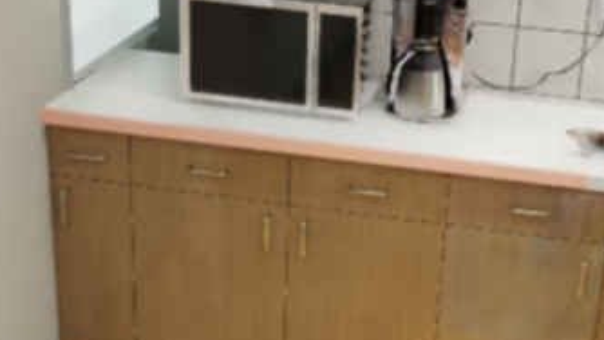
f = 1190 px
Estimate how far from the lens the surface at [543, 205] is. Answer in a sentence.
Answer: I'd say 3.05 metres.
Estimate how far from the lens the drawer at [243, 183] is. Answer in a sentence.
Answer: I'd say 3.24 metres.
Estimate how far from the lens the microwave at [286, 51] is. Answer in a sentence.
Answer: I'd say 3.22 metres.
